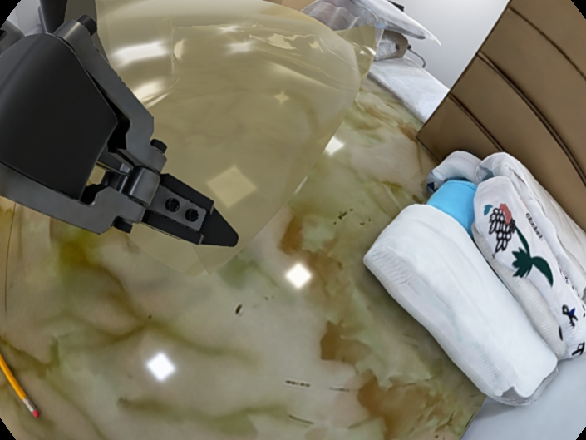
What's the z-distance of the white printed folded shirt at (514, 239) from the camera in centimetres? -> 14.7 centimetres
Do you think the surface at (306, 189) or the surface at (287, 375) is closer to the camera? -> the surface at (287, 375)
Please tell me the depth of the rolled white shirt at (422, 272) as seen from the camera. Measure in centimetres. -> 15.3 centimetres
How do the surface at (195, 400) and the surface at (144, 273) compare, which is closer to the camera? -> the surface at (195, 400)
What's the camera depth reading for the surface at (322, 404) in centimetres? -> 14.4 centimetres
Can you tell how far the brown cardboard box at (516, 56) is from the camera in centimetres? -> 15.2 centimetres
